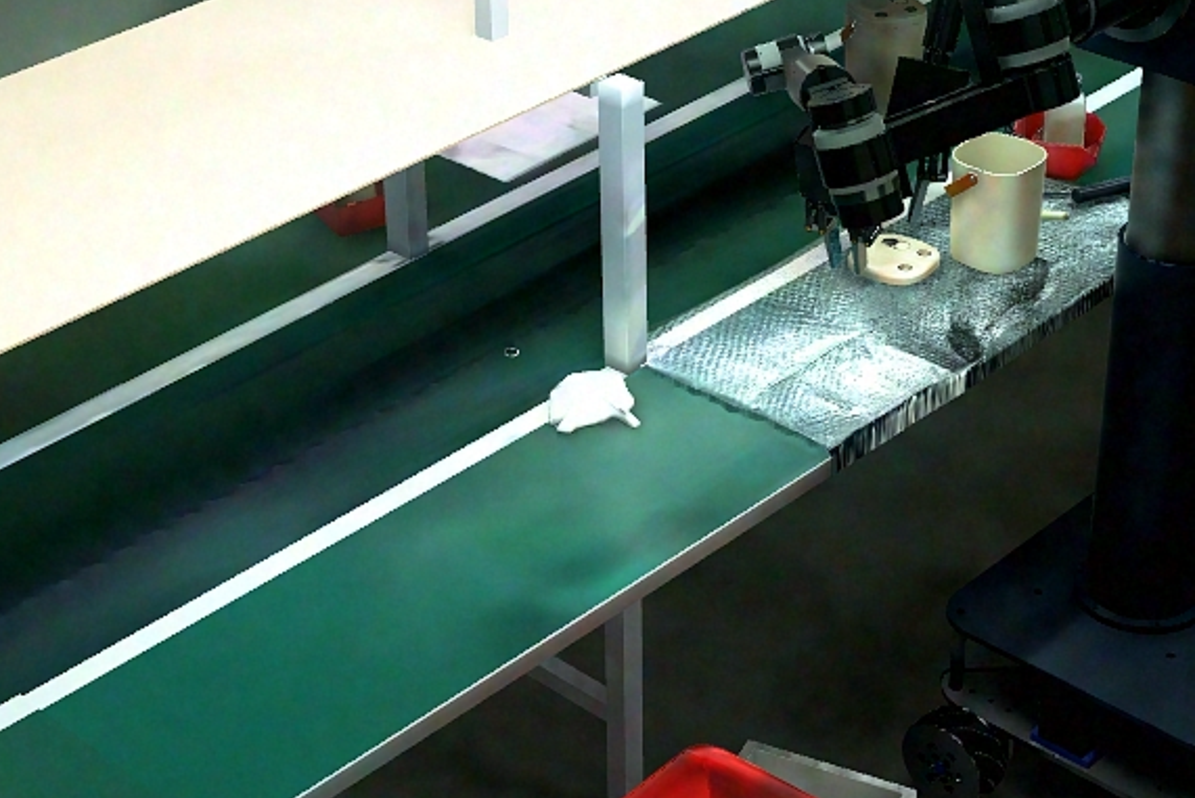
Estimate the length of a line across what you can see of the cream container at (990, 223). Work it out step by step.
Actual size ~ 19.4 cm
Endpoints: (986, 274), (999, 134)
Size in pixels = sqrt((999 - 986)**2 + (274 - 134)**2) = 141 px
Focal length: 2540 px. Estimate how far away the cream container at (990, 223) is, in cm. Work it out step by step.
Distance = focal length * actual size / size in pixels = 2540 * 19.4 / 141 = 349.5 cm
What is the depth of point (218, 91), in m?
3.087
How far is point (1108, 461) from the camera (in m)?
3.472
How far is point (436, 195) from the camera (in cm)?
371.3
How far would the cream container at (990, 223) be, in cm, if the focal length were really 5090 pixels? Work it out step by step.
Distance = focal length * actual size / size in pixels = 5090 * 19.4 / 141 = 700.3 cm
